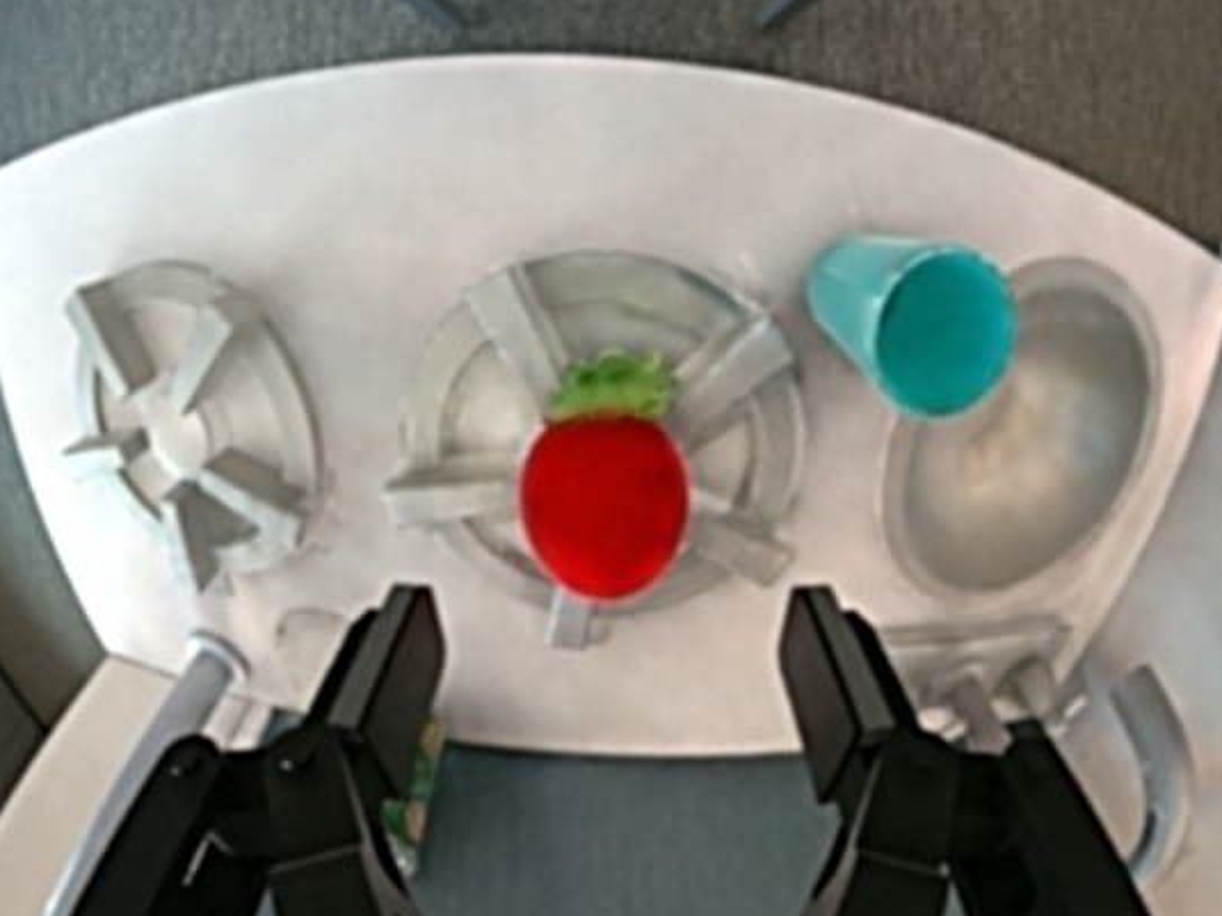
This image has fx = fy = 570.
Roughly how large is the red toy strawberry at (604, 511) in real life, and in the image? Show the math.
Physical span ≈ 6.8 cm
Opposite edges: (604, 352), (604, 600)
Span in the image = 600 - 352 = 248 px
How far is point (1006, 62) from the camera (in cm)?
49.5
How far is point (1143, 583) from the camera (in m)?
0.207
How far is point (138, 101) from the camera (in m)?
0.493
